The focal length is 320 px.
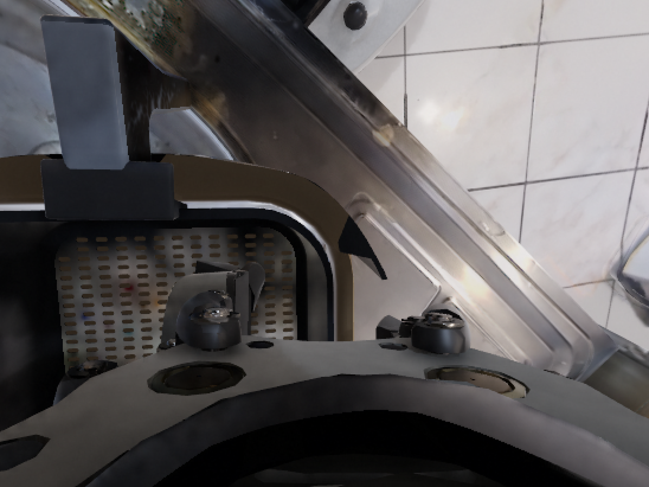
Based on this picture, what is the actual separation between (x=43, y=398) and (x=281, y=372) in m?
0.297

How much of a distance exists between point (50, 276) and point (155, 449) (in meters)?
0.299

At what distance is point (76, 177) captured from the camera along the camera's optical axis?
0.440ft

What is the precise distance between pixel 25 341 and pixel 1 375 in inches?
1.01

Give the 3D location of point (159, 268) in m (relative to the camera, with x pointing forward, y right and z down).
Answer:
(0.250, -0.135, 0.020)

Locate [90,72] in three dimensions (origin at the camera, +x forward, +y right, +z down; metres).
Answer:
(0.124, -0.097, -0.070)

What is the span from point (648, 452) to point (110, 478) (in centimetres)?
4.3

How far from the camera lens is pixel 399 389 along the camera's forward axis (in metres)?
0.019

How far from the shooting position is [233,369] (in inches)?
1.89

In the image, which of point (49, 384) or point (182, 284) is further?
point (49, 384)

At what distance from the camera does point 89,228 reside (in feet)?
0.776

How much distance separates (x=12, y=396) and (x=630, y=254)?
186.9cm

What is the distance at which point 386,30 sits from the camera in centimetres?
70.3

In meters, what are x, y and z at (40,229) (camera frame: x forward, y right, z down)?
(0.211, -0.200, -0.010)

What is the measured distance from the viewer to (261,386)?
42 millimetres

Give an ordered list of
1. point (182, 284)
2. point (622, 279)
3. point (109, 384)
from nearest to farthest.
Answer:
point (109, 384) → point (182, 284) → point (622, 279)

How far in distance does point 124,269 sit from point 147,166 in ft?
0.474

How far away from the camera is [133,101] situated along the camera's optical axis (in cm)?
14.2

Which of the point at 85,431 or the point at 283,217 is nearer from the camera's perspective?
the point at 85,431

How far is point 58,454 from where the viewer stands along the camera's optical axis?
0.026 m

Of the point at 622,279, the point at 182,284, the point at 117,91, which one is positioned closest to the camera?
the point at 182,284

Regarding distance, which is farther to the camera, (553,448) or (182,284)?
(182,284)

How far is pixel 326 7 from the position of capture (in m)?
0.643
